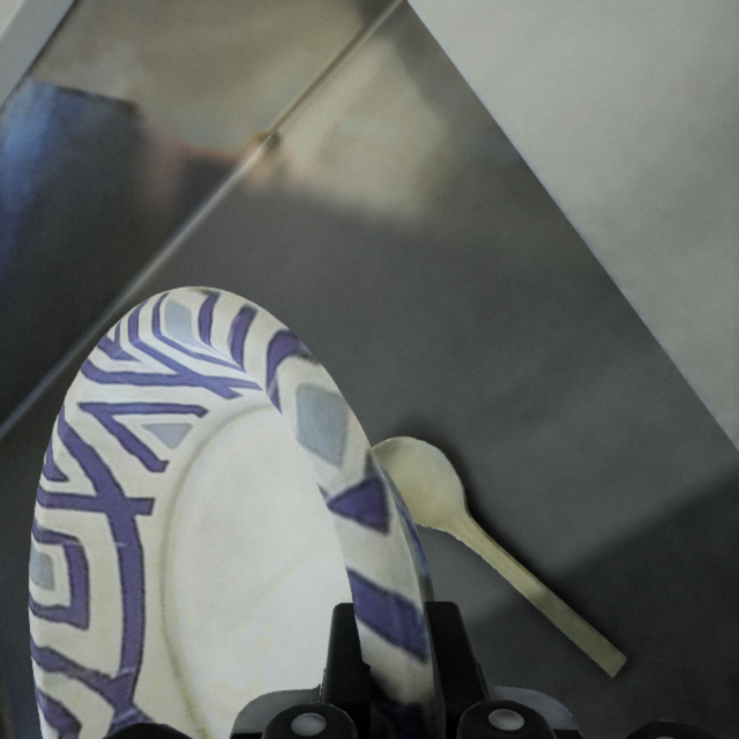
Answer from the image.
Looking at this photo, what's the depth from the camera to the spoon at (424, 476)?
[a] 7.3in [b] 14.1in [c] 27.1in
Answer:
[b]
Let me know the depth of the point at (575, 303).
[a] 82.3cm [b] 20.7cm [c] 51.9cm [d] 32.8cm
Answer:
[d]
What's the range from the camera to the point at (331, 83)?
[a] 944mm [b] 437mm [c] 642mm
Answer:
[b]
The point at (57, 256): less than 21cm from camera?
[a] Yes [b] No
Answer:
[b]
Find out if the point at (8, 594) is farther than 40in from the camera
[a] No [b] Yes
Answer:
[a]
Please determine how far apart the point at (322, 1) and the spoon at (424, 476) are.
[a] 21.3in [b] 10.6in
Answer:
[b]
